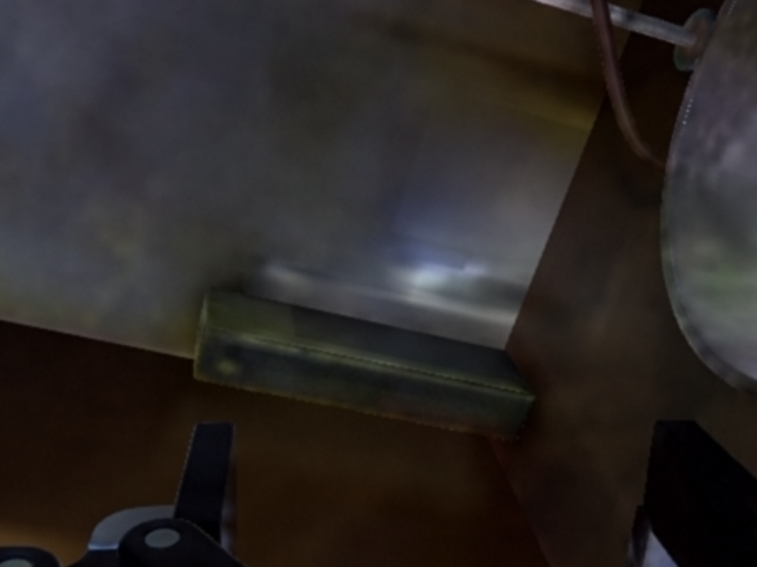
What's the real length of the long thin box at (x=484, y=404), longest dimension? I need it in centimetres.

12.6

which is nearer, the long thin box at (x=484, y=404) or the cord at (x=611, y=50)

cord

